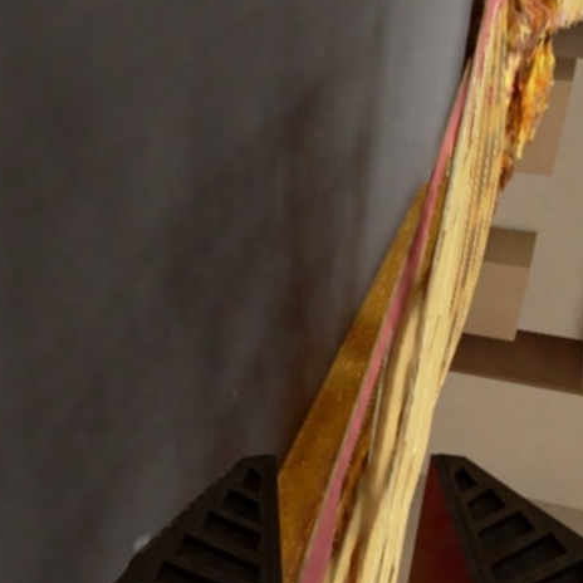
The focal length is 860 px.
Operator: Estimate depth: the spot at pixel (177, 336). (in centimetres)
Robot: Estimated at 14.5 cm.
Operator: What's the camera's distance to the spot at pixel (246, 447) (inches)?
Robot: Looks like 7.9 in.
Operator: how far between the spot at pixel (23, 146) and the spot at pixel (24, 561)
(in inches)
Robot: They're about 2.0 in apart.
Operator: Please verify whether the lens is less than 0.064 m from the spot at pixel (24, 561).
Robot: No.
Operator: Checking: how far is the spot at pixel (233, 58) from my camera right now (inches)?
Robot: 5.9 in, roughly.
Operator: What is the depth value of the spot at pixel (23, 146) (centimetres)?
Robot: Approximately 9.2 cm.
